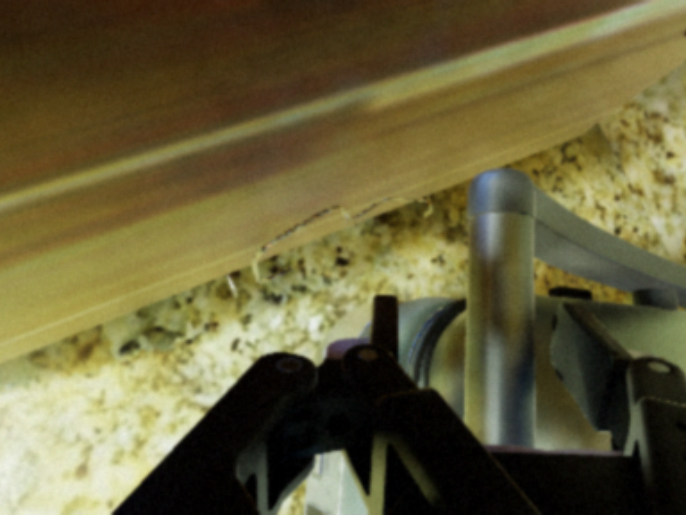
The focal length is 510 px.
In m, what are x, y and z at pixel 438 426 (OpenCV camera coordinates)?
(0.016, 0.029, 0.085)

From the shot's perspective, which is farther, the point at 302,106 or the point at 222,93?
the point at 302,106

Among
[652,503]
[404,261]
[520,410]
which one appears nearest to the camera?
[652,503]

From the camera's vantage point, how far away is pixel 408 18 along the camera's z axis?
119mm

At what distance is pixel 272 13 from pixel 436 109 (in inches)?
4.09

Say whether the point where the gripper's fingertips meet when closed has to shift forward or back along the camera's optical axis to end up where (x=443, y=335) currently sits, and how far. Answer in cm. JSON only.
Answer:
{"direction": "forward", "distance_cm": 7.1}

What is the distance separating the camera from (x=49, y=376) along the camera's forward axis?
0.994ft

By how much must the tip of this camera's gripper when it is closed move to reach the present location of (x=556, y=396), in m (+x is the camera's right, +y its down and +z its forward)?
(0.046, 0.036, 0.040)

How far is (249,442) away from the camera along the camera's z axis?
3.49 inches

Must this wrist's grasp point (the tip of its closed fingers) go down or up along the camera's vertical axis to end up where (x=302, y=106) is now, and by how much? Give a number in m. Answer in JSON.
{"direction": "up", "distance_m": 0.063}

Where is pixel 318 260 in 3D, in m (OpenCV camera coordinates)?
(-0.016, 0.002, 0.347)

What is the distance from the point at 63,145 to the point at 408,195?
233mm

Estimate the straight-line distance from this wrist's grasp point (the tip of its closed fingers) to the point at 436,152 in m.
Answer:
0.112

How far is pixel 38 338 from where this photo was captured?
0.265m

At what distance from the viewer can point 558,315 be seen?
156mm

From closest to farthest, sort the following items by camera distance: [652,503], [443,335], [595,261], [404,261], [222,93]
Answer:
[652,503] < [222,93] < [595,261] < [443,335] < [404,261]

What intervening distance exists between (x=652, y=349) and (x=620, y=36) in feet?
0.441

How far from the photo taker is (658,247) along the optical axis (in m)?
0.403

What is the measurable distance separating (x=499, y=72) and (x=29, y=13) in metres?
0.147

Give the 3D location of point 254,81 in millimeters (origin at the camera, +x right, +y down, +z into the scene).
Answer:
(-20, -40, 118)

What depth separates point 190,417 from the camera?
31.1 centimetres

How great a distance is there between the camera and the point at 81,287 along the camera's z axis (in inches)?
8.38

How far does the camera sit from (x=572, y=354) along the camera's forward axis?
0.143 m

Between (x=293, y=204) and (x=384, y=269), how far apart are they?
0.139m

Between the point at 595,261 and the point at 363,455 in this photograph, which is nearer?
the point at 363,455

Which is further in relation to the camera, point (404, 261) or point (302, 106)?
point (404, 261)

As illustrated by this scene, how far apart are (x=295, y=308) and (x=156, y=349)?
0.087m
